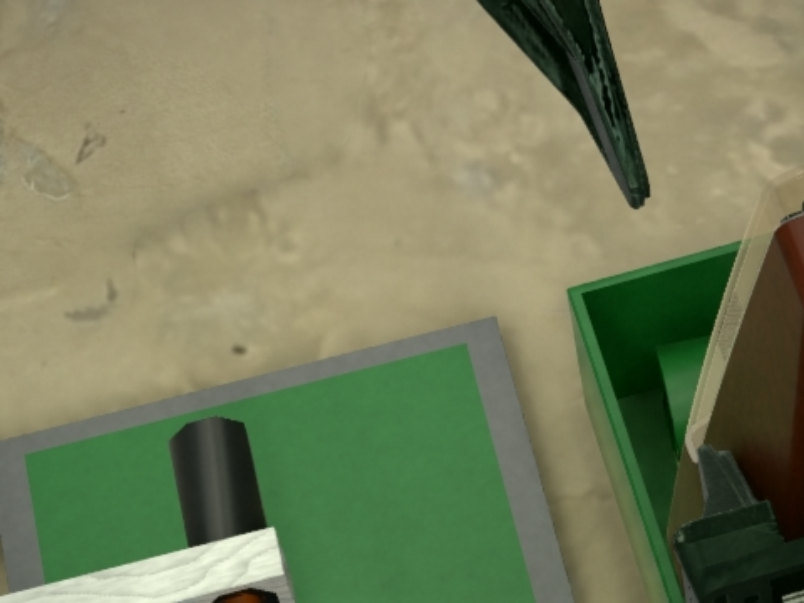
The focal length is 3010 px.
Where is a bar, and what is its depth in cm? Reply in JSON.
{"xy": [206, 471], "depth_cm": 76.1}
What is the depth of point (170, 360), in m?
1.03
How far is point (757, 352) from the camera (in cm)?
70.8
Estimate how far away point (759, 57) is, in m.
1.08
